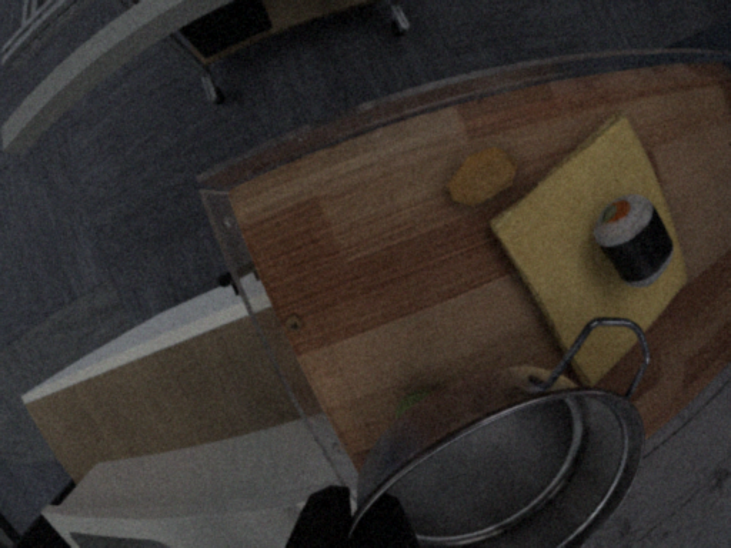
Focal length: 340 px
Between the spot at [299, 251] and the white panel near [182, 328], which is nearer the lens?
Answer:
The spot at [299, 251]
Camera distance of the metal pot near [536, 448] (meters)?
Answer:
Roughly 0.101 m
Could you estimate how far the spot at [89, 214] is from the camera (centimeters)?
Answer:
Roughly 69.1 cm
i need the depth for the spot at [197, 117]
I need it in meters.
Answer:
Roughly 0.670 m
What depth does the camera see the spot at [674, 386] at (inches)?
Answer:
Roughly 6.5 in
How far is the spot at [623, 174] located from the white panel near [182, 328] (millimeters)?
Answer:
Roughly 332 mm
